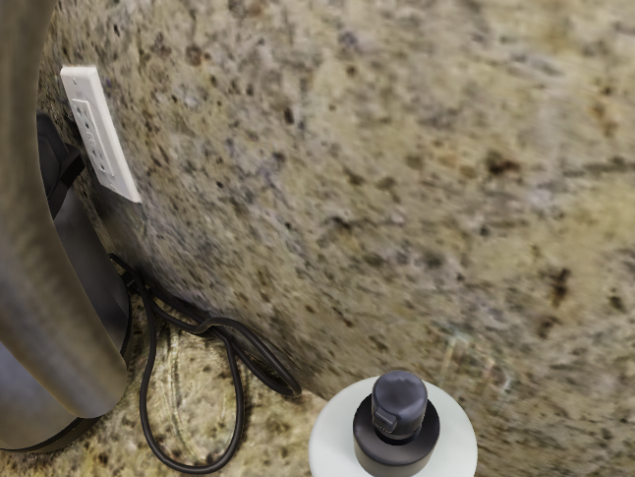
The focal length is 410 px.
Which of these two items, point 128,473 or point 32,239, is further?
point 128,473

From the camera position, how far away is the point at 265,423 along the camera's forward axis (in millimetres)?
314

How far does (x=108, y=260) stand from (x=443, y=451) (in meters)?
0.341

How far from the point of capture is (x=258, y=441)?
11.89 inches

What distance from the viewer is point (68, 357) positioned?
76 mm

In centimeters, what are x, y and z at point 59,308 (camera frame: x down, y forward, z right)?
(1.3, 7.0, -5.2)

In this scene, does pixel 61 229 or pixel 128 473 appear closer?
pixel 61 229

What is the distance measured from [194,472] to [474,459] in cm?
24.3

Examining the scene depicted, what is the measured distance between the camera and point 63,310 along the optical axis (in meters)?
0.071

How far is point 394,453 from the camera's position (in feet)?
0.343

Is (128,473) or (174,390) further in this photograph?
(174,390)

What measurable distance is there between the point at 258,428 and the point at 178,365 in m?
0.106

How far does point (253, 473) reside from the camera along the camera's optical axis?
28.1cm

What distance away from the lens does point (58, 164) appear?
284 mm

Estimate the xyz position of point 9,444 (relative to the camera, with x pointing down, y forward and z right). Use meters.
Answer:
(0.163, 0.248, -0.272)

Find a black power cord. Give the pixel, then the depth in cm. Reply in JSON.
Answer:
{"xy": [131, 283], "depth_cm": 42.6}

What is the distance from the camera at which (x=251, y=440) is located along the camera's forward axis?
0.303 meters

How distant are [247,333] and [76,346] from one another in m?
0.228
